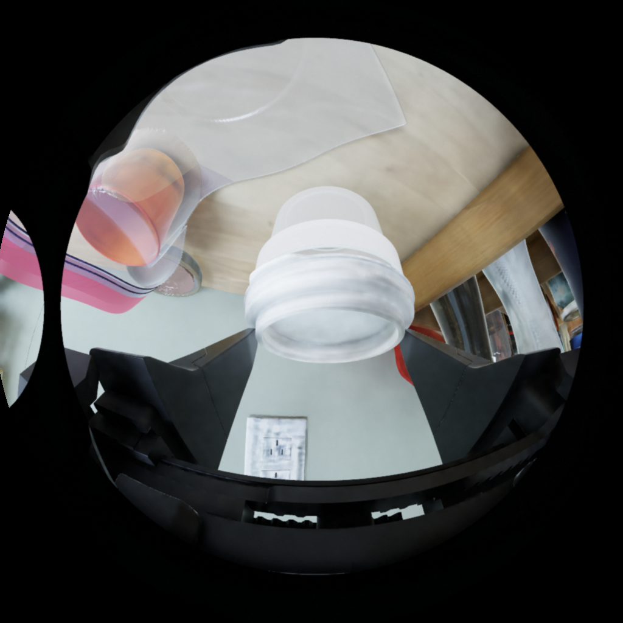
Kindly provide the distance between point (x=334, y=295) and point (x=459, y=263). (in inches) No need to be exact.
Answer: 5 in
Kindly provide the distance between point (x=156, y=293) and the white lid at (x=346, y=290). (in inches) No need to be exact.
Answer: 10 in
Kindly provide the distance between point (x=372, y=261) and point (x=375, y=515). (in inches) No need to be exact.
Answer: 13 in
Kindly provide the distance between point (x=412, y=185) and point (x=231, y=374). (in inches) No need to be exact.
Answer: 6 in
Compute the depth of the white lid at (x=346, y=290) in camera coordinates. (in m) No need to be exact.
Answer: 0.08 m
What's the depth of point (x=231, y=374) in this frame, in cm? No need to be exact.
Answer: 8 cm
